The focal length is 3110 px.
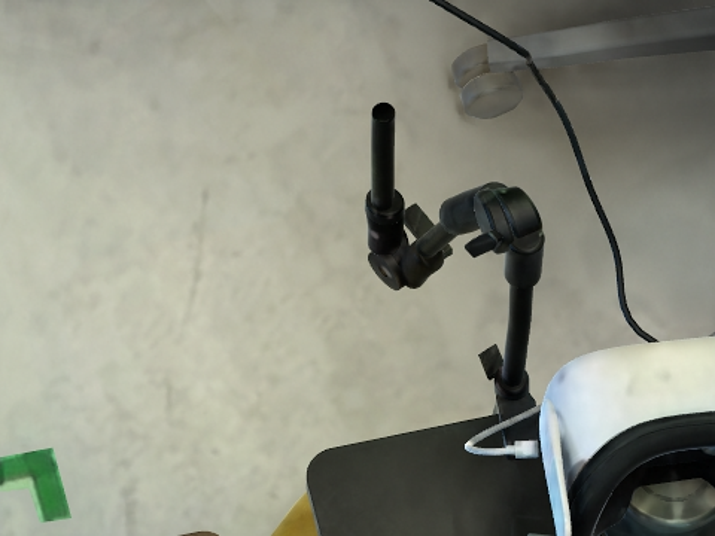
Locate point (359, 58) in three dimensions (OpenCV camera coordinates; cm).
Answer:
(0.2, -20.7, 306.5)

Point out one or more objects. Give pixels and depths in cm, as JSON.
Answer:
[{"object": "headset", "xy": [647, 404], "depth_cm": 188.4}]

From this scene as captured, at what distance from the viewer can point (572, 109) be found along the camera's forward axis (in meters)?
3.041

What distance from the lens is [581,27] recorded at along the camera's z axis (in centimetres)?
295.2

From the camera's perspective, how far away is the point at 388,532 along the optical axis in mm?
2022

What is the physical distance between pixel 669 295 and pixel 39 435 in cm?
60.8

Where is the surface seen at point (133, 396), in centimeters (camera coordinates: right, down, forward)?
(-20.8, 12.0, 288.6)

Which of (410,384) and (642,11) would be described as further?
(642,11)

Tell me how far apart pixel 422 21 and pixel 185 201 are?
1.016 feet

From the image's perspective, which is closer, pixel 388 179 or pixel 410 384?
pixel 388 179

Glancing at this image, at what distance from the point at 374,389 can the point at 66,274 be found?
0.315 metres

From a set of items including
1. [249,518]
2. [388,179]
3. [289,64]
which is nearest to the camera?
[388,179]

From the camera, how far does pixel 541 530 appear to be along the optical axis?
202.5cm

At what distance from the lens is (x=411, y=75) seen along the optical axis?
305.7cm

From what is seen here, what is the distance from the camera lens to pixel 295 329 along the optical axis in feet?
9.586

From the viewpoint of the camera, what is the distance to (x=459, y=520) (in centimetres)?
202.7

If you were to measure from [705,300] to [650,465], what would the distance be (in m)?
0.993

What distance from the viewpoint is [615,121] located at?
9.958ft
